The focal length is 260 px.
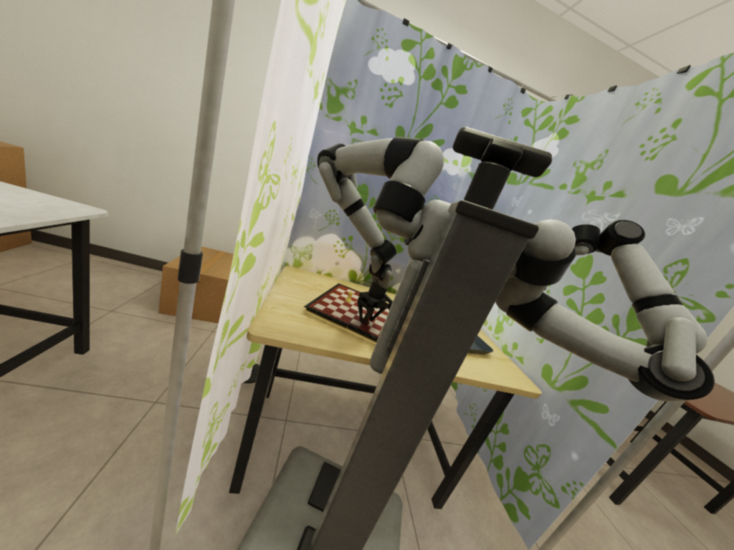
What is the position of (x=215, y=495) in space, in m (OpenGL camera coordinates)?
(-0.561, -0.818, -0.945)

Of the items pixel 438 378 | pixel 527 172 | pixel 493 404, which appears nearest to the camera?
pixel 438 378

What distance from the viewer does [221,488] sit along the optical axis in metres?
0.97

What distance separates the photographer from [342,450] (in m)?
1.26

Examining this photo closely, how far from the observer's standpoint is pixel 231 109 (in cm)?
190.4

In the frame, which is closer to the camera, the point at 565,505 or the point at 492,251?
the point at 492,251

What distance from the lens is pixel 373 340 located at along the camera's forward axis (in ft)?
2.77

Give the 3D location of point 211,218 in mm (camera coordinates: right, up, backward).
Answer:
(-1303, 472, -2146)

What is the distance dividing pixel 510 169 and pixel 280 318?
0.72 m

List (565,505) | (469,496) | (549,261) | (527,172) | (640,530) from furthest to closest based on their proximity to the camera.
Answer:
1. (640,530)
2. (469,496)
3. (565,505)
4. (527,172)
5. (549,261)

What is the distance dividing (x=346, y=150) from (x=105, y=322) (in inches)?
72.72

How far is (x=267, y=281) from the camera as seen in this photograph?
0.81 metres

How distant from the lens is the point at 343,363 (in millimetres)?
1881

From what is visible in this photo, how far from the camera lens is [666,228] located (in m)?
0.70

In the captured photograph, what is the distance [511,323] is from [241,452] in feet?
3.86

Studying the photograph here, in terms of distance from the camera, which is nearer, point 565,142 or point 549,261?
point 549,261

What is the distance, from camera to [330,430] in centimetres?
134.7

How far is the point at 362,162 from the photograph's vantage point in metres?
0.59

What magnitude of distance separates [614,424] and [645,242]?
524 mm

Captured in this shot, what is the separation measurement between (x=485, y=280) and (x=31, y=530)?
4.613ft

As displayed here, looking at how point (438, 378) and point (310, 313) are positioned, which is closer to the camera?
point (438, 378)

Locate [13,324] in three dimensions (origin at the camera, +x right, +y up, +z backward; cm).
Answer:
(-182.1, -25.3, -131.9)

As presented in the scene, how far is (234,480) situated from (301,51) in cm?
131.2
